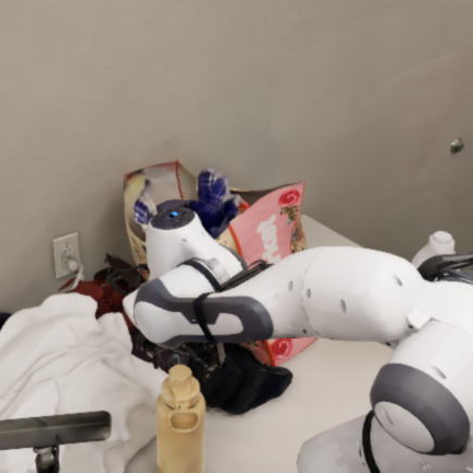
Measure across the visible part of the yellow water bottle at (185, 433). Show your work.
Actual size ≈ 8.8 cm
Endpoints: (156, 433), (204, 433)
Size in the image = 204 − 156 = 48 px
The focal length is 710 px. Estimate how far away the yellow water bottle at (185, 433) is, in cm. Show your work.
Distance from the camera = focal length × actual size / size in the image = 710 × 8.8 / 48 = 130.2 cm
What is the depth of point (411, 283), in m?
0.752
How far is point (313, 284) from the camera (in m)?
0.799
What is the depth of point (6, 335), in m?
1.530
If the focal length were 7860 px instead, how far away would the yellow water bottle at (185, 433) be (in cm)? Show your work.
Distance from the camera = focal length × actual size / size in the image = 7860 × 8.8 / 48 = 1441.0 cm
